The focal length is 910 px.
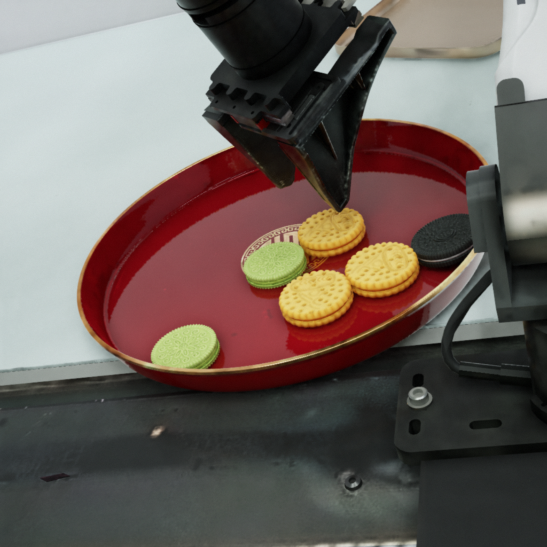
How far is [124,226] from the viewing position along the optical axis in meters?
0.725

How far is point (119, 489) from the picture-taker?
0.513 meters

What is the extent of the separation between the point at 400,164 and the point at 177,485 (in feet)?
1.082

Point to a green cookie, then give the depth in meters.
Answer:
(284,265), 0.628 meters

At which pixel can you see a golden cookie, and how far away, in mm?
(402,269), 580 mm

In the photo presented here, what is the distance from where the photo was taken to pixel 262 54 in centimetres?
54.6

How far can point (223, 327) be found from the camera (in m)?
0.605

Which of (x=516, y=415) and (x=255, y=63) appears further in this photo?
(x=255, y=63)

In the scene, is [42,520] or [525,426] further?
[42,520]

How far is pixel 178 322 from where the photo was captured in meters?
0.625

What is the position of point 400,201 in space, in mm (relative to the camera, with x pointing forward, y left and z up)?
(670, -93, 53)

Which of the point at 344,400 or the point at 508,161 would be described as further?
the point at 344,400

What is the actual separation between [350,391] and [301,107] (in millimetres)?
173

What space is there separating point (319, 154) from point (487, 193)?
196 mm

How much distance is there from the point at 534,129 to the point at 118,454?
0.304 meters

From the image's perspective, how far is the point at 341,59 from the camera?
22.28 inches

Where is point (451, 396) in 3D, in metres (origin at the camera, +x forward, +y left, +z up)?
(0.470, -0.092, -0.063)

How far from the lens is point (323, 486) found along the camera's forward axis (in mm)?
473

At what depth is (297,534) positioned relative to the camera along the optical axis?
45.3cm
